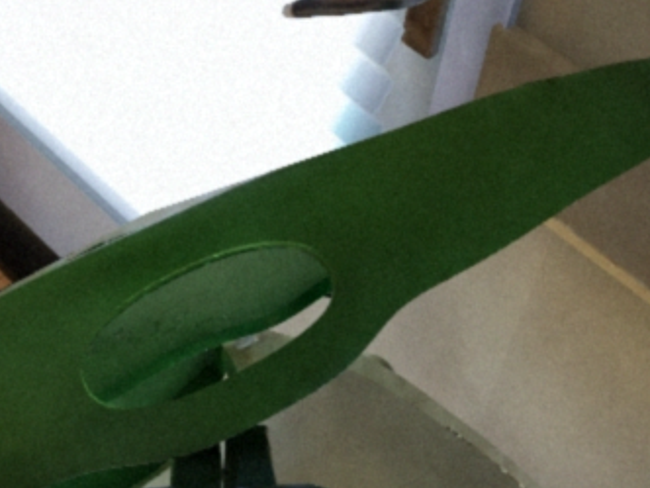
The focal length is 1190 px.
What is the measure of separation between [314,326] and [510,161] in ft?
0.174

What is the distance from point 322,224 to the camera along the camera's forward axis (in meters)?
0.194

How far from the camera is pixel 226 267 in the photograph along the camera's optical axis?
32.7cm

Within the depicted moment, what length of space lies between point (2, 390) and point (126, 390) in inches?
7.32

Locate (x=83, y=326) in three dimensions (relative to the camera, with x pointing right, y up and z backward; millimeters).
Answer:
(-37, -12, -178)

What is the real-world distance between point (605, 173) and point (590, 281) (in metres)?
0.509

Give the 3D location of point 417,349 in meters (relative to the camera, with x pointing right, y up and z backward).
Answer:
(0.052, -0.060, -0.678)

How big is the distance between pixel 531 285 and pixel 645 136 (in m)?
0.485

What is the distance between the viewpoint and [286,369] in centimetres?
17.6

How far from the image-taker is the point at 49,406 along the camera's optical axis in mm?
171

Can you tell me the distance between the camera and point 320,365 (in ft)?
0.581

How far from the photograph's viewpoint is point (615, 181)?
68.6cm

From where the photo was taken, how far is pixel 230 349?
39.5cm

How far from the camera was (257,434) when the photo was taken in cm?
17.9

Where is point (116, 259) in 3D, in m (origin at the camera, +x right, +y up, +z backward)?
(-0.033, -0.002, -0.184)

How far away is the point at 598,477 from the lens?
642mm

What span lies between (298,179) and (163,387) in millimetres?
201

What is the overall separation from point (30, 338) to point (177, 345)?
198 millimetres
